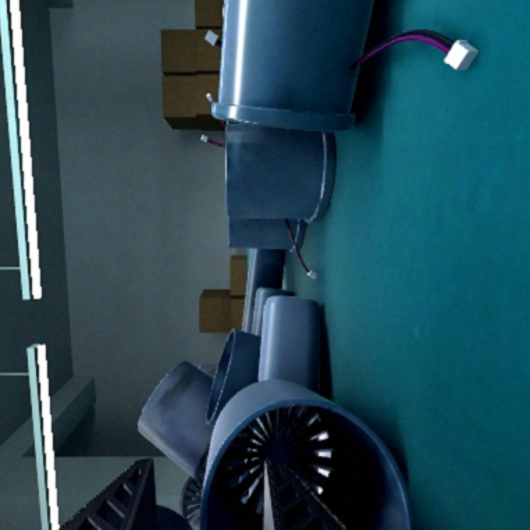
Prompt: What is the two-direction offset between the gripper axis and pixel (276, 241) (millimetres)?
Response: Right 38 mm; up 51 mm.

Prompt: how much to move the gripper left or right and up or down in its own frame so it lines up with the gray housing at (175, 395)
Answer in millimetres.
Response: Left 35 mm; down 55 mm.

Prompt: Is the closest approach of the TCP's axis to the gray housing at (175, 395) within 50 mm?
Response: No.

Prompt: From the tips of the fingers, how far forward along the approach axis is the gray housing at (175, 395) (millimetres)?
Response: About 114 mm.

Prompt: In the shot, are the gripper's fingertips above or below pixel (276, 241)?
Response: Below.

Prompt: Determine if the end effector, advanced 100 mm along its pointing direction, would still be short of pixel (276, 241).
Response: Yes.

